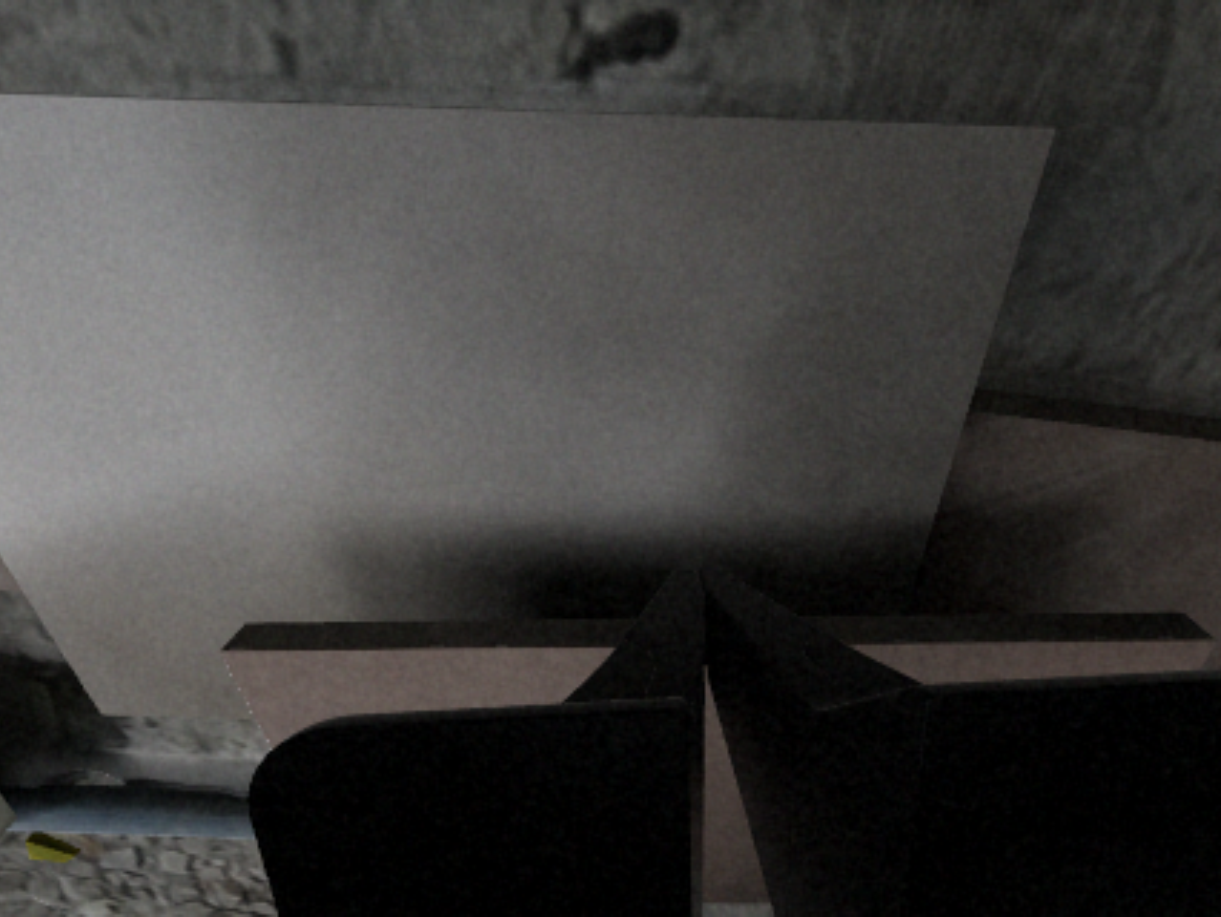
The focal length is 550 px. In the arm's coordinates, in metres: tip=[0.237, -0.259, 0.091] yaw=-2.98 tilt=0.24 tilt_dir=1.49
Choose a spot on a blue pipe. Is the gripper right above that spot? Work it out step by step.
Blue pipe: pixel (224, 812)
Going straight down, the gripper lands at: (691, 519)
Error right in the image ≈ -0.213 m
Error up in the image ≈ -0.184 m
Image right, in the arm's axes = (cos(yaw), sin(yaw)) = (cos(-2.98), sin(-2.98)) = (-0.987, -0.161)
Image up, in the arm's axes = (-sin(yaw), cos(yaw)) = (0.161, -0.987)
Move = error right · image right + error up · image up = -0.213 · (-0.987, -0.161) + (-0.184) · (0.161, -0.987) = (0.181, 0.216) m
New position = tip + move = (0.237, -0.259) + (0.181, 0.216) = (0.418, -0.043) m
Distance to move = √(0.181² + 0.216²) = 0.282 m
Lined up (within 0.02 m)? 0.282 ≥ 0.02, so no
